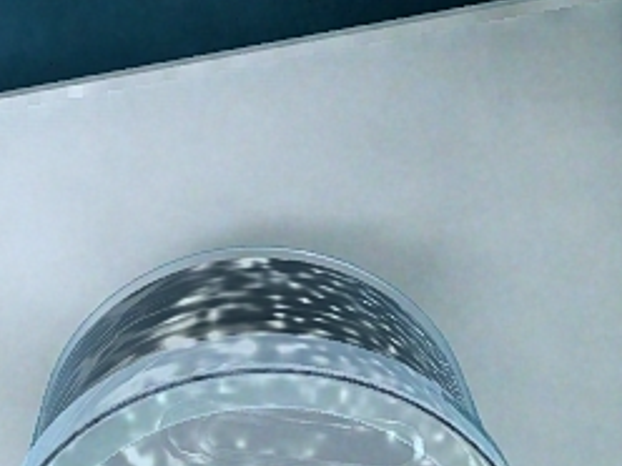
At what distance from the camera does the spot at column 485, row 296 appear in mm? Just the number. 199
At what distance from the camera does the spot at column 289, row 73 appear in mm? Just the number. 186
At what distance from the camera does the spot at column 390, row 63 appear in mm? Just the number. 186
At what distance from the camera does the spot at column 377, row 116 appear in mm? Just the number. 188
At what distance from the camera does the spot at column 159, row 186 appear in mm? Just the number. 190
